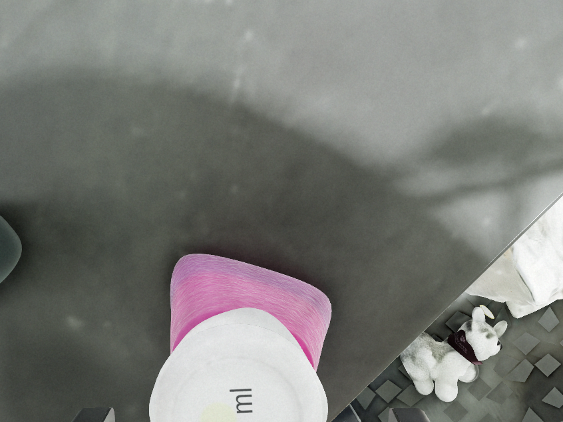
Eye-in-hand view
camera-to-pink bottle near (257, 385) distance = 6.6 inches
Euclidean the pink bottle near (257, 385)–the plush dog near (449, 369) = 40.9 inches
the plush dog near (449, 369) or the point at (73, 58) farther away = the plush dog near (449, 369)
